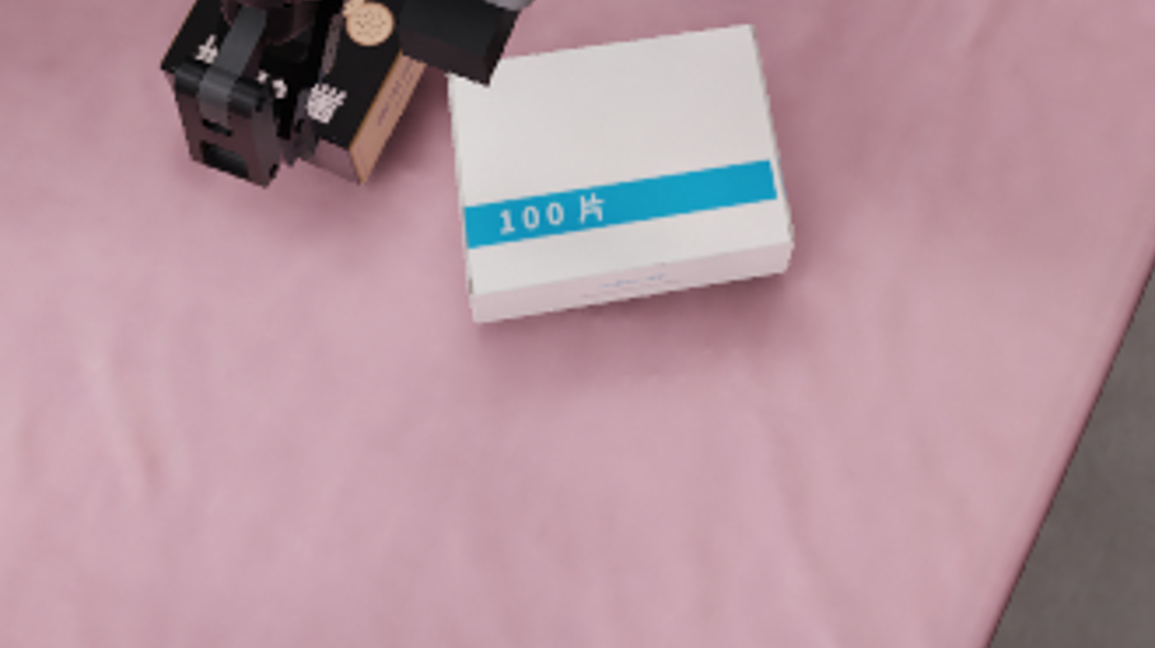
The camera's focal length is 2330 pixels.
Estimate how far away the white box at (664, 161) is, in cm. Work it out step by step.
True span ≈ 12.6 cm
Edges: (459, 196), (776, 143)
Span in the image = √((776 − 459)² + (196 − 143)²) = 321 px
Distance from the camera = focal length × true span / span in the image = 2330 × 12.6 / 321 = 91.5 cm
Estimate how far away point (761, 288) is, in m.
0.954
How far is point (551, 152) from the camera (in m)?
0.916
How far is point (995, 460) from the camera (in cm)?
93.9
